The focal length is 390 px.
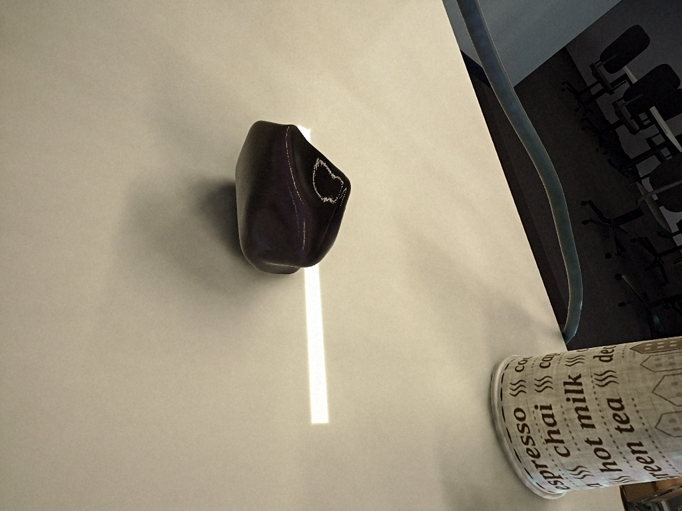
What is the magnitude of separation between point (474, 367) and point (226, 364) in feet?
0.548

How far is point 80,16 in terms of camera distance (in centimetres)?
18.4

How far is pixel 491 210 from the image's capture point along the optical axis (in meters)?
0.373

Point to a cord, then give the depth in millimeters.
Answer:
(573, 270), 290 millimeters

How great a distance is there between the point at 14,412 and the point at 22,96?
11.9 cm

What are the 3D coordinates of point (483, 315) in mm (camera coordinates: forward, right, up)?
(285, 105, -44)

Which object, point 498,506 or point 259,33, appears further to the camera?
point 259,33

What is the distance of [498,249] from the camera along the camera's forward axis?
34.6 centimetres

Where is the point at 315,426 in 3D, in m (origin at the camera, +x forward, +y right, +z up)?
(0.167, -0.011, -0.074)

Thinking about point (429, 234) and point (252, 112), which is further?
point (429, 234)

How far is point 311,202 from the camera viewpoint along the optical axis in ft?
0.507

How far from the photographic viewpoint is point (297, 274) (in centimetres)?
19.6

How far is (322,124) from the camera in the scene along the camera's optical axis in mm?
265

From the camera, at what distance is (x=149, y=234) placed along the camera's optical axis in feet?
0.521

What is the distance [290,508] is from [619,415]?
169mm

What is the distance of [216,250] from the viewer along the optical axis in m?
0.174

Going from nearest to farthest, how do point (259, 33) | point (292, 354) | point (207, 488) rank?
point (207, 488), point (292, 354), point (259, 33)

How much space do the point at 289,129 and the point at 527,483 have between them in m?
0.239
